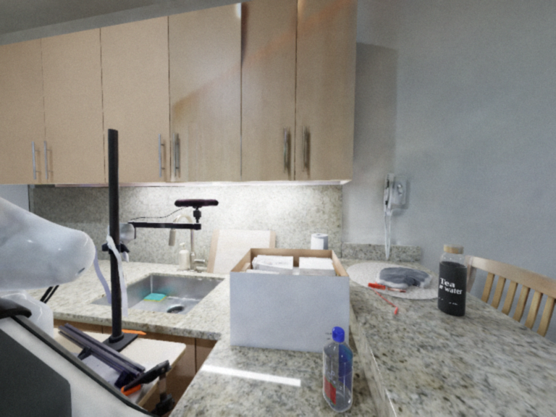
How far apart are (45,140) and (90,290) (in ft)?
3.350

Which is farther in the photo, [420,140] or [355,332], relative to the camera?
[420,140]

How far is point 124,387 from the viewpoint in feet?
1.582

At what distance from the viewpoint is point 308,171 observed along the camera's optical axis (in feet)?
3.195

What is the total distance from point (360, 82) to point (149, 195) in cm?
167.6

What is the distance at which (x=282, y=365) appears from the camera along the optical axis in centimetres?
58.8

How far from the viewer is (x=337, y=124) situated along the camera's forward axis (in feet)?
3.083

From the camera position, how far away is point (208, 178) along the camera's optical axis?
106.9 centimetres

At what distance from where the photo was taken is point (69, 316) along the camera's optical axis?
33.47 inches

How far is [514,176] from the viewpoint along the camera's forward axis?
1100 mm

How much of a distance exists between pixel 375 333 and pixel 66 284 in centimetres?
163.2

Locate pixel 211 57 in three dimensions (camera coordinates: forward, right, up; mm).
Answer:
(1034, -355, 801)

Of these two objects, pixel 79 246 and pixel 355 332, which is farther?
pixel 355 332

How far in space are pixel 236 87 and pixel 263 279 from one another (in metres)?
0.958

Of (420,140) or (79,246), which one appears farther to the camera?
(420,140)

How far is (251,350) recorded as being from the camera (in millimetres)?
647

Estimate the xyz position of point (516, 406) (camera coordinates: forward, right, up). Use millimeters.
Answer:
(362, 443, -368)
